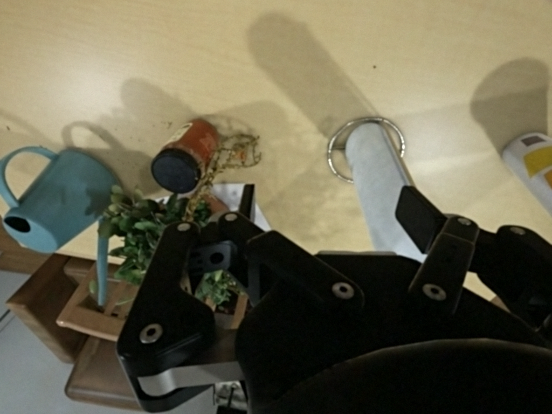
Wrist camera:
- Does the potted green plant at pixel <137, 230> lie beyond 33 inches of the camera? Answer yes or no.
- No
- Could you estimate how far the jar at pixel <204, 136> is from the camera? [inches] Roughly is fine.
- 18 inches
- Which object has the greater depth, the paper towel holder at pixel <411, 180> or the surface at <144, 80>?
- The surface at <144, 80>
